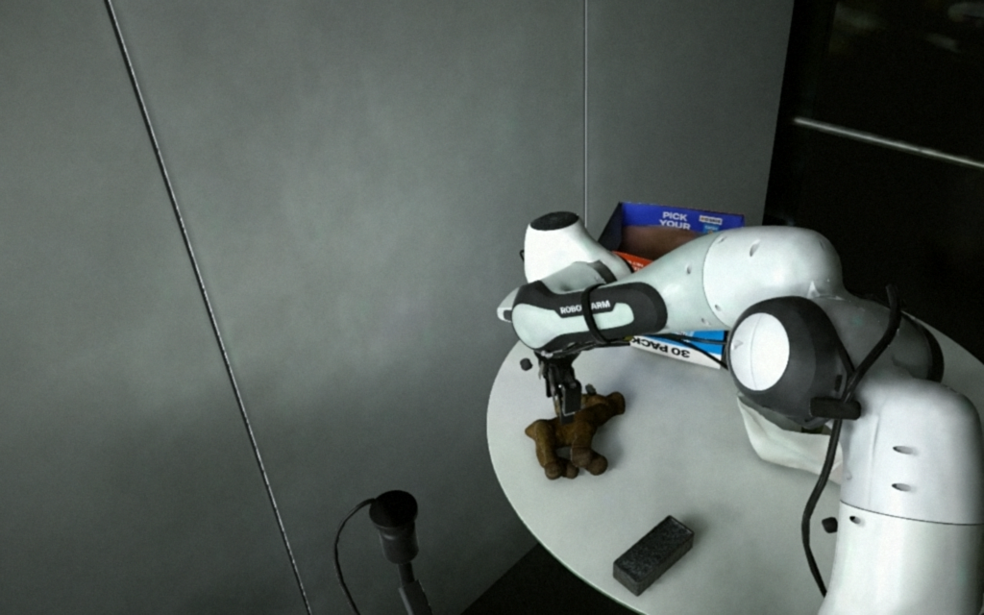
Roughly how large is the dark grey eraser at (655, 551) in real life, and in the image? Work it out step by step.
True size ≈ 13.0 cm
Endpoints: (620, 584), (685, 525)
Apparent size = √((685 − 620)² + (584 − 525)²) = 88 px
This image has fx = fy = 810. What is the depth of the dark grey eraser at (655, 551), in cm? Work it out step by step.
Distance = focal length × true size ÷ apparent size = 810 × 13.0 ÷ 88 = 119.7 cm
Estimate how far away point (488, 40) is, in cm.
157.6
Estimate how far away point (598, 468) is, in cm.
128.7
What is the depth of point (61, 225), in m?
1.120
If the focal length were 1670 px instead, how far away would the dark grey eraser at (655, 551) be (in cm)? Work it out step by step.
Distance = focal length × true size ÷ apparent size = 1670 × 13.0 ÷ 88 = 246.7 cm
